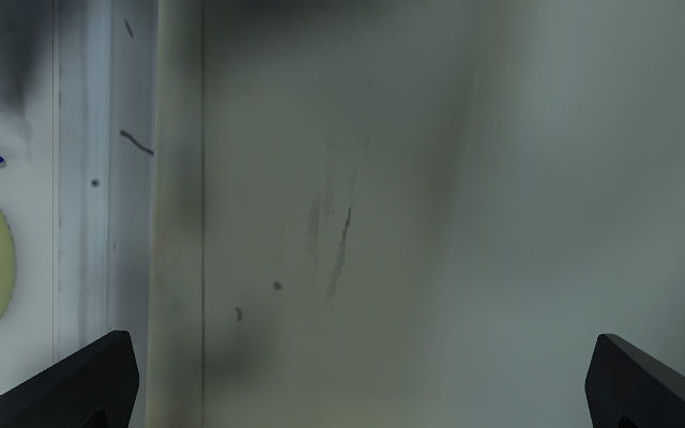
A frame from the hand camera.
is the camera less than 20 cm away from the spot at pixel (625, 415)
Yep
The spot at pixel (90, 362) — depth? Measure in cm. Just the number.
9.7
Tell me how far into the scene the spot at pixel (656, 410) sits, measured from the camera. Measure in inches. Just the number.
3.4
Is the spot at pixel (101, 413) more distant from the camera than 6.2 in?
Nope
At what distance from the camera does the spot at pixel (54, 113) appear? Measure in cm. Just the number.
21.4
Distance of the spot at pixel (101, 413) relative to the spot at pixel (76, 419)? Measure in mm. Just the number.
10
